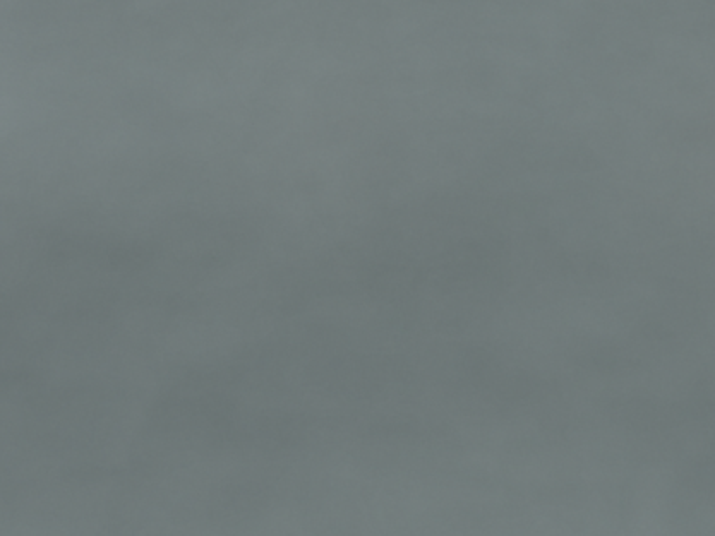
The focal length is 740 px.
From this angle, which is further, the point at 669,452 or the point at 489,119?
the point at 489,119

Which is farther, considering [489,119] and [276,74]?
[276,74]

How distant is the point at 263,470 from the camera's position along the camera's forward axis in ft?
0.68

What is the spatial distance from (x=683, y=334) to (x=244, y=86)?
18.5 cm

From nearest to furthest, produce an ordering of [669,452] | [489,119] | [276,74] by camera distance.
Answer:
[669,452] → [489,119] → [276,74]

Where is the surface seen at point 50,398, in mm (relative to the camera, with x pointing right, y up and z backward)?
(-84, -38, -232)

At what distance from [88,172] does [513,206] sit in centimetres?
14.7

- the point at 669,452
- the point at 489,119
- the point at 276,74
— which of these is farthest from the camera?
the point at 276,74

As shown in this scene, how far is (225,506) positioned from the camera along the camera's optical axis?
0.20 m

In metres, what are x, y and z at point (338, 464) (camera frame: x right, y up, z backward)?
(-0.004, -0.053, -0.203)

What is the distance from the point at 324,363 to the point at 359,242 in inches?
1.74

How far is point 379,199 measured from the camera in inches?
9.96

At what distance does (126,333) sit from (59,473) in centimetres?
4.4

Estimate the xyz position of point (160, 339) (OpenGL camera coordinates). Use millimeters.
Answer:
(-56, -22, -237)

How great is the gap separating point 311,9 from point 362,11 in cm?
2.1

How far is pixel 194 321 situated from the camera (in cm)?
23.8

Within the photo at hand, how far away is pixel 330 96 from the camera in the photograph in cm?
28.5

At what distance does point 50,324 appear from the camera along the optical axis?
0.25 metres

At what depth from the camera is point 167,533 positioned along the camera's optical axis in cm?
20.2

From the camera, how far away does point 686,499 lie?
177 millimetres

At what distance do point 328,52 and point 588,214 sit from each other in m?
0.12

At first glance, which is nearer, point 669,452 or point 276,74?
point 669,452

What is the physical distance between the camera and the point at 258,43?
1.011 feet
